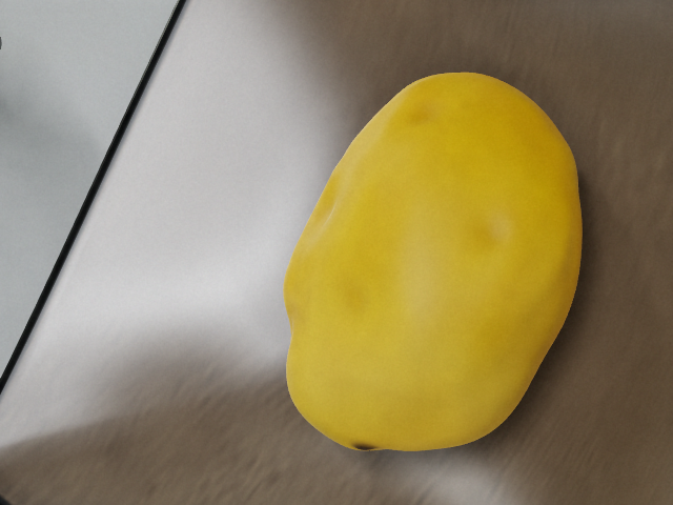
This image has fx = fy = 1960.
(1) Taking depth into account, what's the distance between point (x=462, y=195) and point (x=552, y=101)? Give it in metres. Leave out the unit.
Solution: 0.058
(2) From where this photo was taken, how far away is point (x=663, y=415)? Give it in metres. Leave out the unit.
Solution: 0.451
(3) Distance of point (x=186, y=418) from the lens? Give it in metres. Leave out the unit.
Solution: 0.496
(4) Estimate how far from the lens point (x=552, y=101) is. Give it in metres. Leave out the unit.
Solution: 0.482
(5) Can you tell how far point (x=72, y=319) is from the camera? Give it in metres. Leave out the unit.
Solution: 0.503
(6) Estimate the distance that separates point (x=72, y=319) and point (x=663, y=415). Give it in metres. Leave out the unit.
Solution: 0.153
